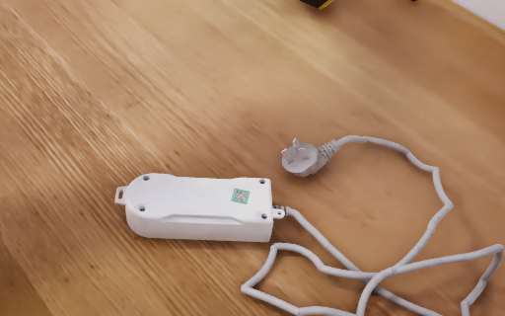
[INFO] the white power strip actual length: 14.9 centimeters
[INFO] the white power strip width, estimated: 5.6 centimeters
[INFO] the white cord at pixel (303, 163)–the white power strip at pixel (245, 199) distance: 8.2 centimeters
